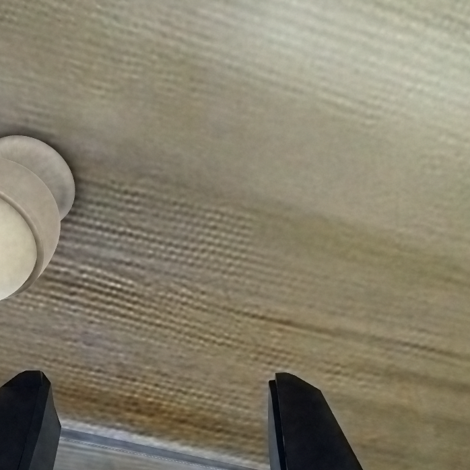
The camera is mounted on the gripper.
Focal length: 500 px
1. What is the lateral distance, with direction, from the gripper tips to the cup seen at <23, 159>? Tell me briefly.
Just about 2.4 inches to the left.
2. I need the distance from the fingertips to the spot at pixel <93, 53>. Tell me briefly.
About 5.3 inches from the spot at pixel <93, 53>.
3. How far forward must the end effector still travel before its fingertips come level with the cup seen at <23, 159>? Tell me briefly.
4.2 inches.
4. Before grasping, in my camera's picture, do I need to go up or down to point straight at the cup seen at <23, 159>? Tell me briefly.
Up, in the image.
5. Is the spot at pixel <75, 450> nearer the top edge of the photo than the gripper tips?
No.
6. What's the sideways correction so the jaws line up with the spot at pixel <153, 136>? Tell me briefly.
About 0.3 inches to the left.
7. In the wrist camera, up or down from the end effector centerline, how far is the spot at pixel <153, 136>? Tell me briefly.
Looks like 1.5 inches up.
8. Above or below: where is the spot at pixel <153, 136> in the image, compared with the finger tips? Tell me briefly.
The spot at pixel <153, 136> appears above the finger tips in the image.
